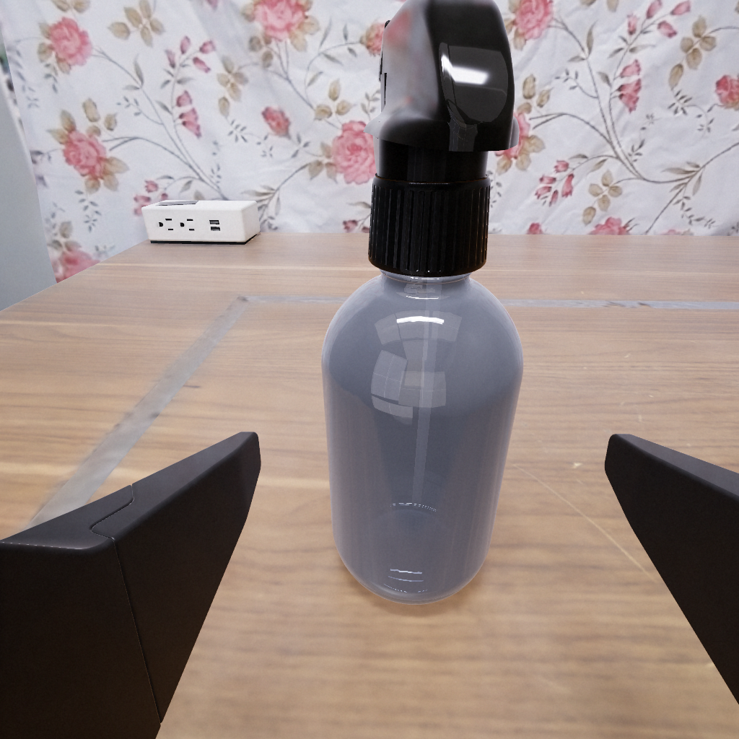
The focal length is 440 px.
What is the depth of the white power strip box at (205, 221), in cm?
58.7
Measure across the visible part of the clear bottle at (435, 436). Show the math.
Actual size: about 5.6 cm
Endpoints: (324, 436), (510, 436)
Size in pixels = 510 - 324 = 186 px
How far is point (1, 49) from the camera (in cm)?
117.4
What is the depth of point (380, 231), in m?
0.111
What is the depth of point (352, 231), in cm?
67.5
